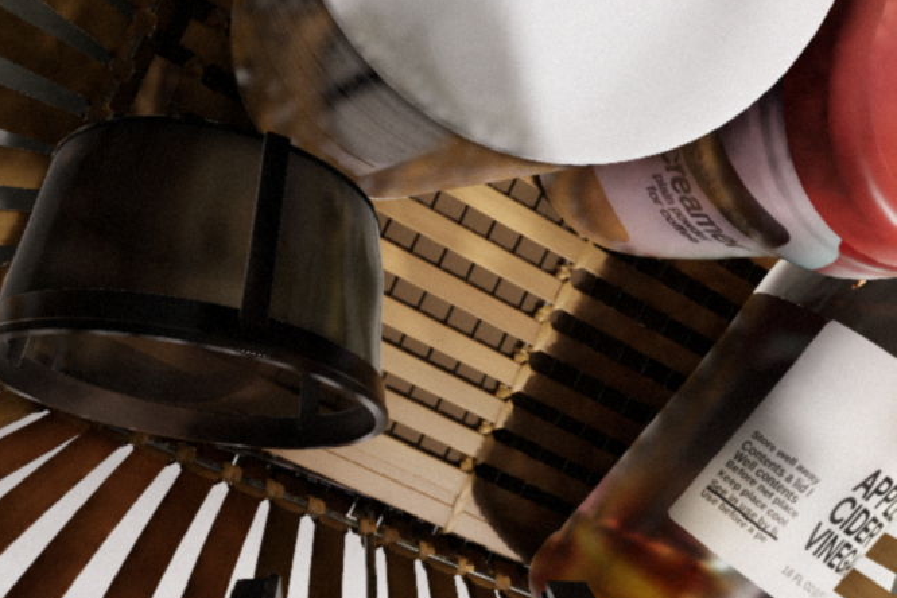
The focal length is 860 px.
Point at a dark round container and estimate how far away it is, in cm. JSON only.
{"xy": [221, 307], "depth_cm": 15.5}
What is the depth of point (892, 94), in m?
0.138
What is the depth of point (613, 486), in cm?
24.4
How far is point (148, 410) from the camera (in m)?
0.230
